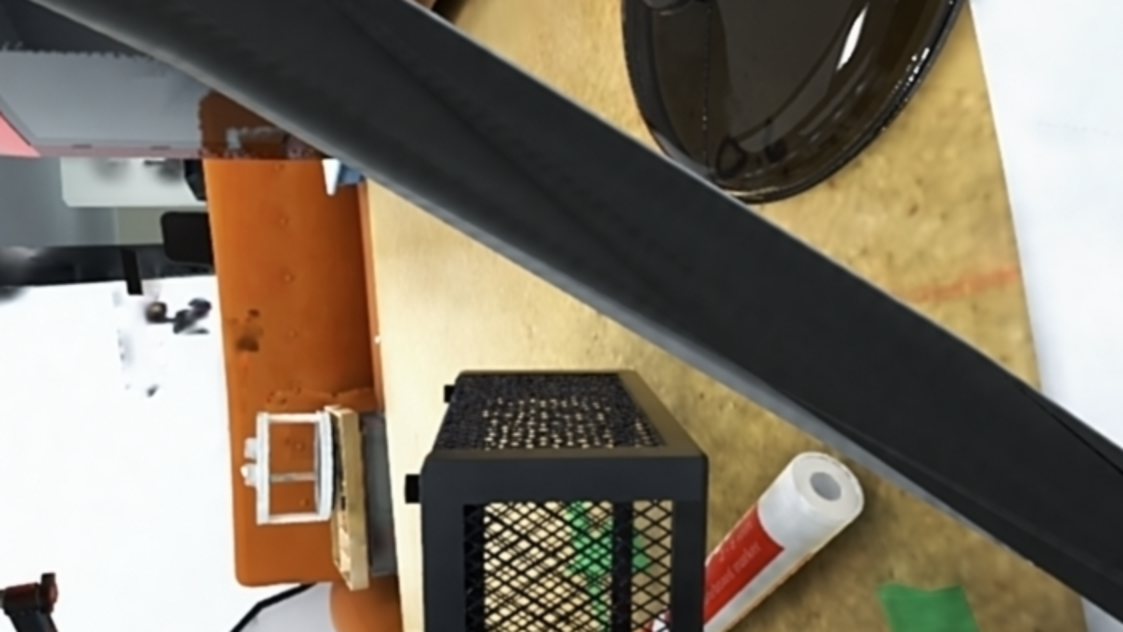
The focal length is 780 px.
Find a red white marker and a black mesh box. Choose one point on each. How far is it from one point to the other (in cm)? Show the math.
Red white marker: at (751, 564), depth ≈ 19.6 cm
Black mesh box: at (658, 464), depth ≈ 16.1 cm
Difference across the image ≈ 4.3 cm
Depth difference = 19.6 - 16.1 = 3.5 cm
Straight-line distance = sqrt(difference across the image^2 + depth difference^2) = sqrt(4.3^2 + 3.5^2) = 5.5 cm
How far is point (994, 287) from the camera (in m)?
0.149
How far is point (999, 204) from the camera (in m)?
0.147
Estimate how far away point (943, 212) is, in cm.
15.8
